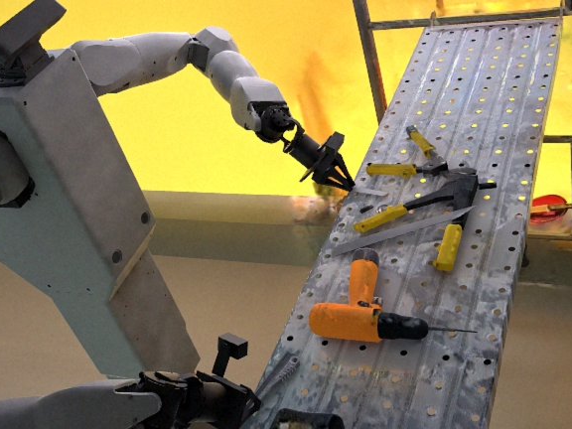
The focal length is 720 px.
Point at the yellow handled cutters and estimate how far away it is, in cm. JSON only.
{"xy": [376, 169], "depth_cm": 156.6}
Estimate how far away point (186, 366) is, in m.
1.80
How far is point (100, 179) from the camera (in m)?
1.39
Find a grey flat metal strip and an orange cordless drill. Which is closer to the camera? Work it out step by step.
Grey flat metal strip: at (349, 247), depth: about 142.2 cm
Orange cordless drill: at (351, 316), depth: about 121.2 cm
Comparison: 121.2 < 142.2
Answer: orange cordless drill
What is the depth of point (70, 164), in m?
1.31
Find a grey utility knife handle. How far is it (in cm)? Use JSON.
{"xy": [280, 374], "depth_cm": 120.7}
